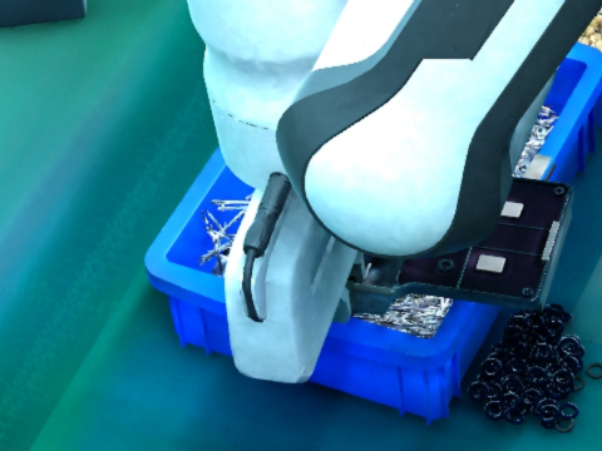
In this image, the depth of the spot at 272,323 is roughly 120.4 centimetres.
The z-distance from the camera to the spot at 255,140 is 119.6 centimetres.
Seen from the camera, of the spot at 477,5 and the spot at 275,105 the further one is the spot at 275,105.
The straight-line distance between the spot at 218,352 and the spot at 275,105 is 31.3 centimetres.
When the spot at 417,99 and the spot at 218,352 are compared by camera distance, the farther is the spot at 218,352.
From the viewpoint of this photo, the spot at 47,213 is 155.0 centimetres away.
